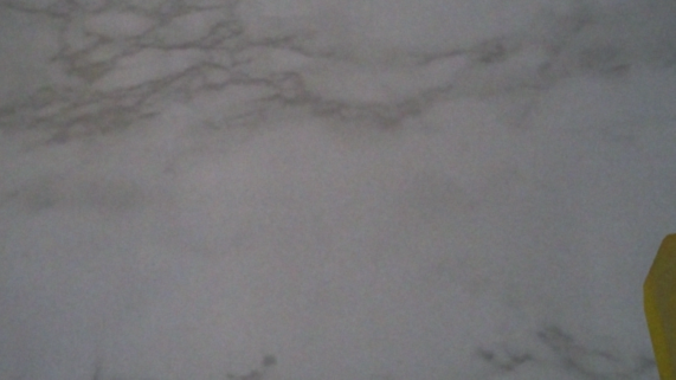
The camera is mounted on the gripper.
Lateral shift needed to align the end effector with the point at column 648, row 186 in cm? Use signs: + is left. -11.3
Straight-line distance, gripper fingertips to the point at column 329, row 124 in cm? 17.3
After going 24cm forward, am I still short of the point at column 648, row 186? No
